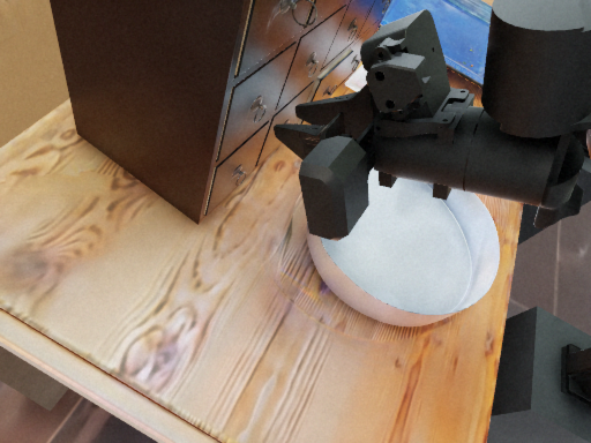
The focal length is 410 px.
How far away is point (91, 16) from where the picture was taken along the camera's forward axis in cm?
31.9

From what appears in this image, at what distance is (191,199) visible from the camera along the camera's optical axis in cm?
42.4

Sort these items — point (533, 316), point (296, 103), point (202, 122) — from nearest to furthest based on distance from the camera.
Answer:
point (202, 122) < point (296, 103) < point (533, 316)

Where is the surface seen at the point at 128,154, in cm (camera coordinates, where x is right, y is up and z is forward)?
(-17.5, 7.1, 43.2)

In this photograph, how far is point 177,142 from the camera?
0.370 metres

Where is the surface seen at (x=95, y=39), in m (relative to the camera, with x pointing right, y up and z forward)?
(-0.164, 0.148, 0.336)

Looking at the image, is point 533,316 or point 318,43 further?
point 533,316

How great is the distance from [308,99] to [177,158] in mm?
209

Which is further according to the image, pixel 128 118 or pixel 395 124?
pixel 128 118

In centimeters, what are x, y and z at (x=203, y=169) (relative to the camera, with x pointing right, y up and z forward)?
(-8.4, 4.8, 37.5)

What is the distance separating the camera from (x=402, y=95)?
0.777ft

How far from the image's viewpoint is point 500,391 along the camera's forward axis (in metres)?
0.524

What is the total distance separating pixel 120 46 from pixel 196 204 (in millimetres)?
161

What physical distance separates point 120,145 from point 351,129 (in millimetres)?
244

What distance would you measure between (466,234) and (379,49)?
39.3cm

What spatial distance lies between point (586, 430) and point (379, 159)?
43.2 cm

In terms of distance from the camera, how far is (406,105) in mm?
240

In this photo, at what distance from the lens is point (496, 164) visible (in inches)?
9.89

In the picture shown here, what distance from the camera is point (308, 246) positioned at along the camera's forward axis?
481 millimetres

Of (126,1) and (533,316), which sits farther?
(533,316)

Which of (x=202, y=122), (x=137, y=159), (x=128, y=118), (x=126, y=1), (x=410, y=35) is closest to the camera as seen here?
(x=410, y=35)

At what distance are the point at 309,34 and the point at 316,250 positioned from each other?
0.217 meters

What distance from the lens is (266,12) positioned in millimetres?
267
